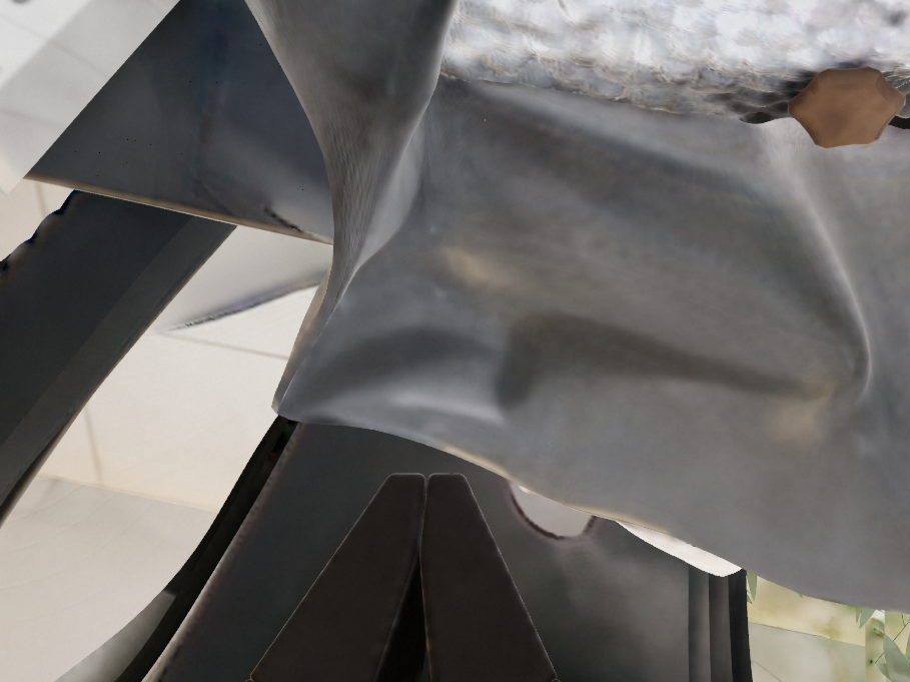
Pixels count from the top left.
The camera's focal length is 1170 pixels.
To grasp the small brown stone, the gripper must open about 19 mm.
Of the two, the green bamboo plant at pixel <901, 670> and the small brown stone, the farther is the green bamboo plant.
